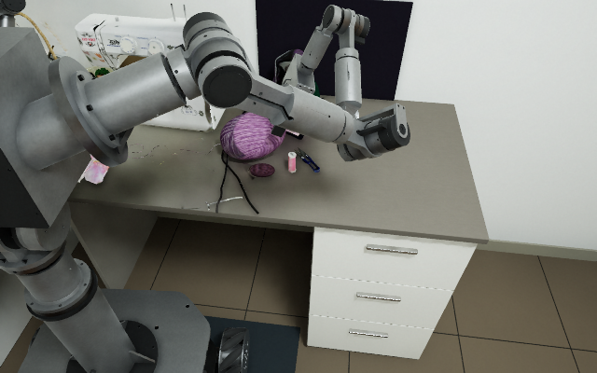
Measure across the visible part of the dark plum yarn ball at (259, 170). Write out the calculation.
Physical size ≈ 7.2 cm
Edge pixels: (248, 170), (275, 170)
Size in the image = 275 − 248 = 27 px
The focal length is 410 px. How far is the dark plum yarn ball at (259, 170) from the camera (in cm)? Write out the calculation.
Depth = focal length × physical size ÷ size in the image = 410 × 7.2 ÷ 27 = 109.3 cm
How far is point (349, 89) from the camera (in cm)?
82.4
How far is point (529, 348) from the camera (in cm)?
156.3
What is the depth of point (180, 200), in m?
1.056
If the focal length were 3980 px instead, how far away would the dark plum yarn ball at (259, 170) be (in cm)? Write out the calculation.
Depth = focal length × physical size ÷ size in the image = 3980 × 7.2 ÷ 27 = 1061.3 cm
